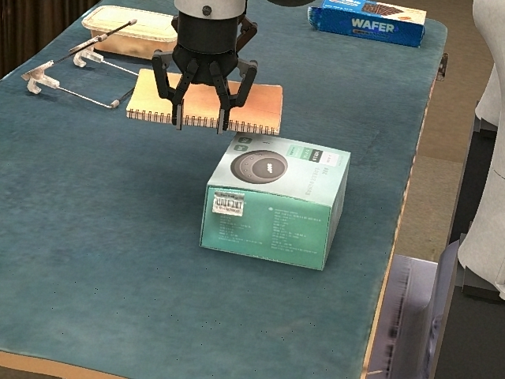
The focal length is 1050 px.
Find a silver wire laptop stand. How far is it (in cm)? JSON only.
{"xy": [87, 53], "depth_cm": 183.5}
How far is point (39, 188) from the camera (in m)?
1.458
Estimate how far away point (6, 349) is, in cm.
114.0
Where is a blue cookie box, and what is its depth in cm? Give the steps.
Position in the image: (368, 25)
Edges: (307, 9), (425, 29)
Apparent size = √((425 - 307)² + (29 - 9)²) = 120 px
True size ≈ 24.0 cm
Distance from the camera = focal length × true size / apparent size = 1050 × 24.0 / 120 = 210.0 cm
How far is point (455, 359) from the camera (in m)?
1.394
